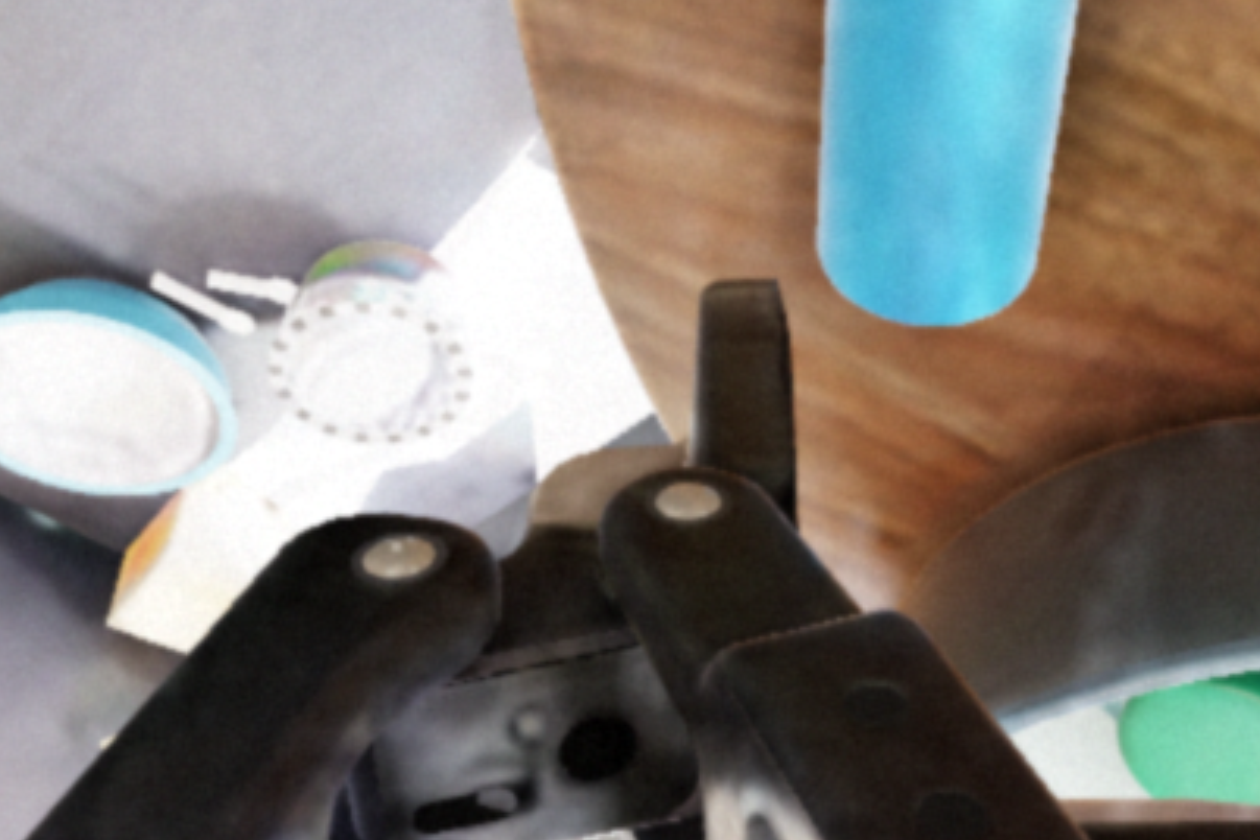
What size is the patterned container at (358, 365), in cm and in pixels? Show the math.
Actual span ≈ 12.4 cm
Edges: (273, 343), (469, 343)
Span in pixels = 469 - 273 = 196 px
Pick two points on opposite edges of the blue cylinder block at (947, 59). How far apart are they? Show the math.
Actual span ≈ 2.8 cm
Edges: (824, 54), (1068, 65)
Span in pixels = √((1068 - 824)² + (65 - 54)²) = 244 px
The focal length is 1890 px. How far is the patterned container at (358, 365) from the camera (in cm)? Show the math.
Depth = focal length · actual span / span in pixels = 1890 · 12.4 / 196 = 119.6 cm
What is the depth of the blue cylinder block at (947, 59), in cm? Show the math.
Depth = focal length · actual span / span in pixels = 1890 · 2.8 / 244 = 21.7 cm
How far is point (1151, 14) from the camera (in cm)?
24.2
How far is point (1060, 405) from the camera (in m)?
0.299
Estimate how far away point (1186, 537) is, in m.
0.262
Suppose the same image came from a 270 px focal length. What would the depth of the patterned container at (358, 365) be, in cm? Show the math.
Depth = focal length · actual span / span in pixels = 270 · 12.4 / 196 = 17.1 cm
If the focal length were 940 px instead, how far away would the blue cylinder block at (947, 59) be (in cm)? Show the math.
Depth = focal length · actual span / span in pixels = 940 · 2.8 / 244 = 10.8 cm
